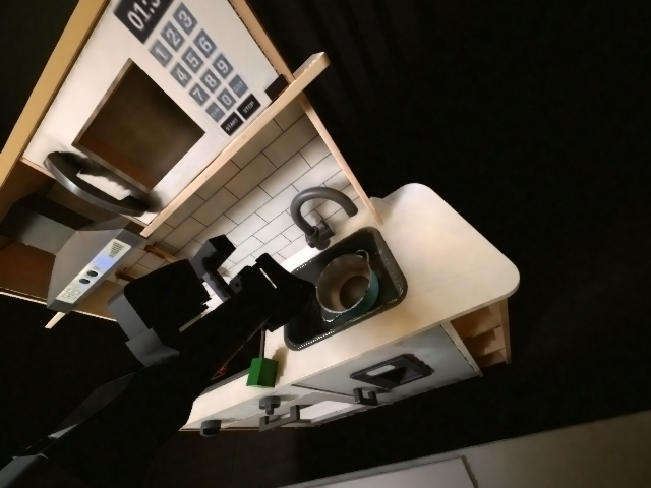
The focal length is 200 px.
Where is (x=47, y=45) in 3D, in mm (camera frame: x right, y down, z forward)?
(-1399, -1000, 1021)

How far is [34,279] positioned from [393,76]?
1272mm

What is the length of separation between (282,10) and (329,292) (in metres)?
1.02

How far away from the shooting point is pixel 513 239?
29.06 inches

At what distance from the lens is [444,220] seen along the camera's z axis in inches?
12.66

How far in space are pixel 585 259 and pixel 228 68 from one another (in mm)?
984

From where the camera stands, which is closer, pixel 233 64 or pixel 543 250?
pixel 233 64

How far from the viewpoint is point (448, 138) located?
1089mm

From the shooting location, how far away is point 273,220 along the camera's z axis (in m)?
0.43

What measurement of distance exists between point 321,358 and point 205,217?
0.34m

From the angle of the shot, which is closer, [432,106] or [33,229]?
[33,229]

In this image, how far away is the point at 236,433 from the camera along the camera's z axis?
96.3cm

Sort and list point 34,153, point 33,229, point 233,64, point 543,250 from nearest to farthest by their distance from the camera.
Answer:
point 233,64 → point 34,153 → point 33,229 → point 543,250

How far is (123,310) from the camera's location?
6.86 inches

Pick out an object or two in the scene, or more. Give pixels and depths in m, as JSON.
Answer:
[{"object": "green block", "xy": [263, 371], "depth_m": 0.326}, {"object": "pot", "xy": [354, 285], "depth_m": 0.428}, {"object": "microwave", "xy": [168, 87], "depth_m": 0.201}, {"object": "tap spout", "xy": [338, 197], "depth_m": 0.337}]

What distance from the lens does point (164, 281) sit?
19.1cm

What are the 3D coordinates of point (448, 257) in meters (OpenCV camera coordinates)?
(0.172, 0.019, 0.285)

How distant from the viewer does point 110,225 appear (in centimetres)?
31.1
